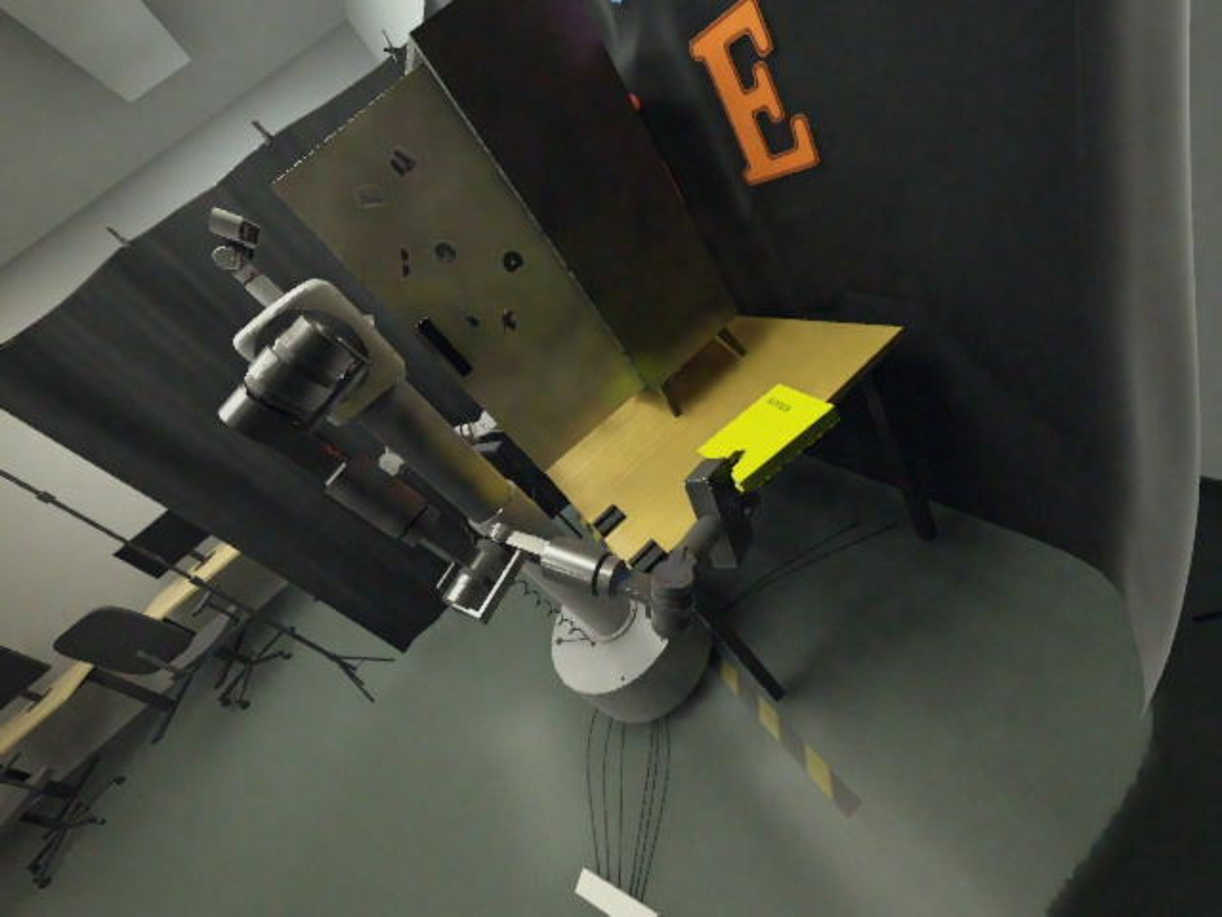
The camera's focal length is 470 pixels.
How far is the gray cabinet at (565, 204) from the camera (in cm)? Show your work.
Real size: about 66.6 cm
Opposite edges: (420, 343), (646, 128)
Size in the image = sqrt((646 - 420)^2 + (343 - 128)^2) = 312 px
Depth = focal length * real size / size in the image = 470 * 66.6 / 312 = 100.3 cm
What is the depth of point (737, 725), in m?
1.381
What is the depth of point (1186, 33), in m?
0.363
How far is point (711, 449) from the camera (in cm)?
103.7
